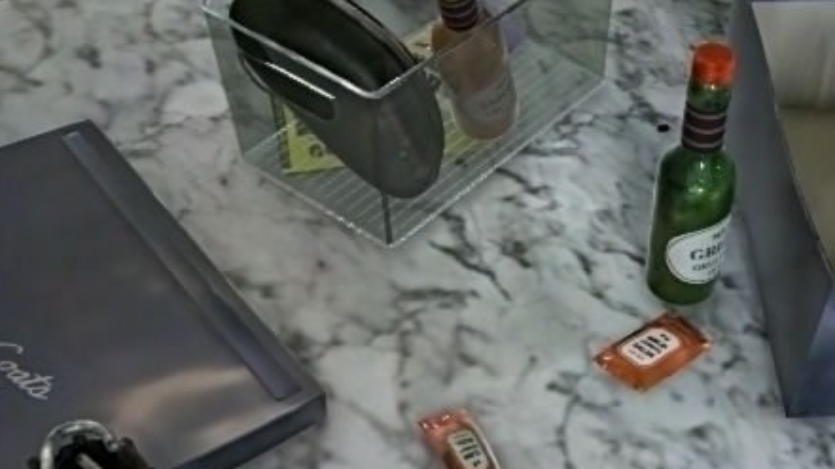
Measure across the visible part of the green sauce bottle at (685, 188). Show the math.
Physical span ≈ 4.8 cm
Edges: (655, 185), (734, 195)
Span in pixels = √((734 − 655)² + (195 − 185)²) = 80 px
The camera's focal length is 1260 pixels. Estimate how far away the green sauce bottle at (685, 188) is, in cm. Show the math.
Distance from the camera = focal length × physical span / span in pixels = 1260 × 4.8 / 80 = 75.6 cm
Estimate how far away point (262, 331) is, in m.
0.76
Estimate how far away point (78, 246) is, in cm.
79.6
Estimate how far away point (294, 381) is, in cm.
73.7
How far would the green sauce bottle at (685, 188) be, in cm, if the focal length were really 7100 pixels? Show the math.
Distance from the camera = focal length × physical span / span in pixels = 7100 × 4.8 / 80 = 426.0 cm
